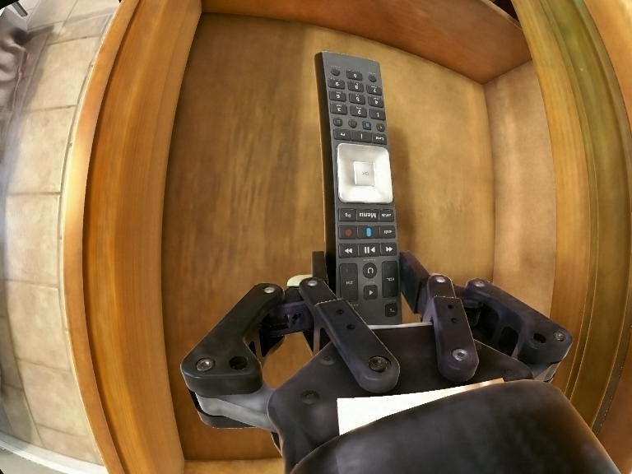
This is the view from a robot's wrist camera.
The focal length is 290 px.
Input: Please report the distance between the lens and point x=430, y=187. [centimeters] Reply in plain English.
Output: Somewhere near 29.2 centimetres.
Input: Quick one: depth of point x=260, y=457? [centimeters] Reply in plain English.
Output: Estimated at 23.7 centimetres.
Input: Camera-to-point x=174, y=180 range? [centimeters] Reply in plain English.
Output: I'd estimate 21.9 centimetres.
